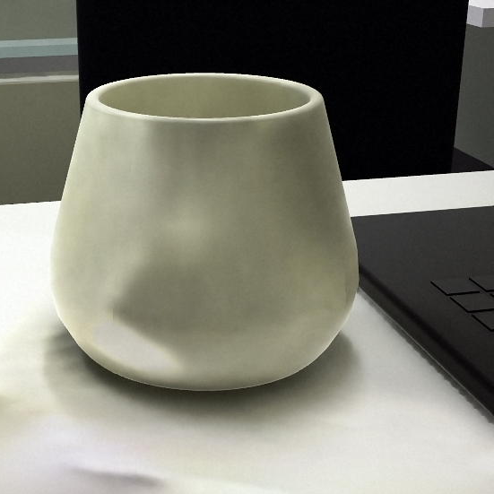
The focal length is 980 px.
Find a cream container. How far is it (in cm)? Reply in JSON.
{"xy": [182, 177], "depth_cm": 33.0}
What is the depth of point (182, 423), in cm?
34.0
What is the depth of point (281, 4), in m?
1.035
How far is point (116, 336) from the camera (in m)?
0.349
